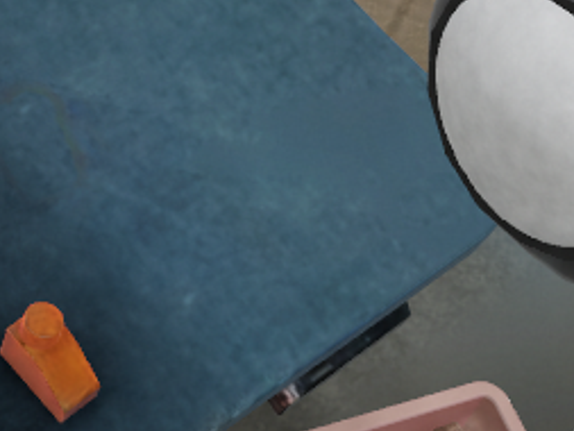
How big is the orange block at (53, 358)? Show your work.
True size ≈ 7.2 cm
Edge pixels: (19, 319), (89, 401)
Apparent size = √((89 − 19)² + (401 − 319)²) = 108 px
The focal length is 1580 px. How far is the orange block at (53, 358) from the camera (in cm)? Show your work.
Depth = focal length × true size / apparent size = 1580 × 7.2 / 108 = 105.3 cm
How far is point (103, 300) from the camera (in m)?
1.068
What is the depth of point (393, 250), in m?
1.132
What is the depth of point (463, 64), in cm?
39.2
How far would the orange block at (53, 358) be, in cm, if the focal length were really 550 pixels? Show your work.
Depth = focal length × true size / apparent size = 550 × 7.2 / 108 = 36.7 cm
